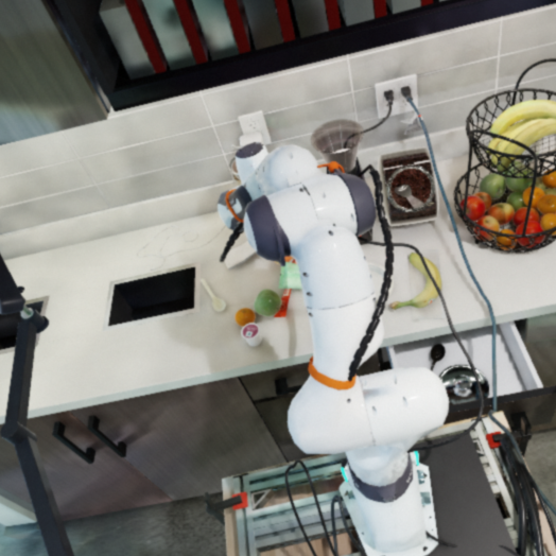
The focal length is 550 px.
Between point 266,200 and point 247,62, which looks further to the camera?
point 247,62

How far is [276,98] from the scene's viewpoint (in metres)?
1.497

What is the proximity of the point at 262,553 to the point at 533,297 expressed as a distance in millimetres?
853

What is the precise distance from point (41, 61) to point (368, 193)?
65.3cm

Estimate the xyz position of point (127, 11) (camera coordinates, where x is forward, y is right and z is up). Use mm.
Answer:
(994, -275, 489)

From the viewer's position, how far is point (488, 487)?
3.553 feet

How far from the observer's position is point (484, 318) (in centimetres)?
133.2

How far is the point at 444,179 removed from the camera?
1.645 metres

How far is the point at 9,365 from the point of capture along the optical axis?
1582 millimetres

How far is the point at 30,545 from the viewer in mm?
2152

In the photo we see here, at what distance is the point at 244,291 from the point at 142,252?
0.404m

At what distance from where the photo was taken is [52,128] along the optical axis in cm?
112.2

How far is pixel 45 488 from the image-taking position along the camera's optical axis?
779 millimetres

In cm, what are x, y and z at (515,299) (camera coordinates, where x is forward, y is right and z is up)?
(134.2, 58.3, -5.3)

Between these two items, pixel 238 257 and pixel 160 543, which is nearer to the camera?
pixel 238 257

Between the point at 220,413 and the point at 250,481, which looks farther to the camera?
the point at 220,413

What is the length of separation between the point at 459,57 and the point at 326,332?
101.5 cm
